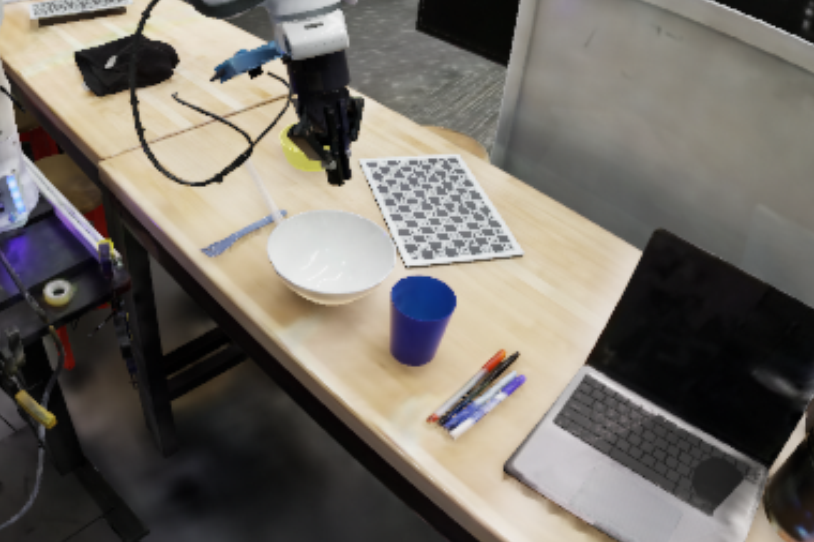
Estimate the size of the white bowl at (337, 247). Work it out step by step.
Physical size ≈ 17.6 cm
Edges: (268, 257), (396, 257)
Size in the image = 396 - 268 = 128 px
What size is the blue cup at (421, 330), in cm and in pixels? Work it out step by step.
Physical size ≈ 11.6 cm
Edges: (420, 366), (424, 276)
Size in the image = √((424 - 420)² + (366 - 276)²) = 90 px
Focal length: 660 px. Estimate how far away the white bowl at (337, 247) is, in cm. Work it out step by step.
Depth = focal length × physical size / size in the image = 660 × 17.6 / 128 = 90.8 cm
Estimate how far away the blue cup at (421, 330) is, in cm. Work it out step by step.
Depth = focal length × physical size / size in the image = 660 × 11.6 / 90 = 85.1 cm
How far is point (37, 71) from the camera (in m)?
1.469
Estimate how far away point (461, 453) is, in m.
0.709
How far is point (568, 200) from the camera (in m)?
1.318
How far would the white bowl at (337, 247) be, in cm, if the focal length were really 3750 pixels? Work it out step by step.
Depth = focal length × physical size / size in the image = 3750 × 17.6 / 128 = 515.6 cm
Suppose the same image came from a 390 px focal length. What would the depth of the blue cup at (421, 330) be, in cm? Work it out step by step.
Depth = focal length × physical size / size in the image = 390 × 11.6 / 90 = 50.3 cm
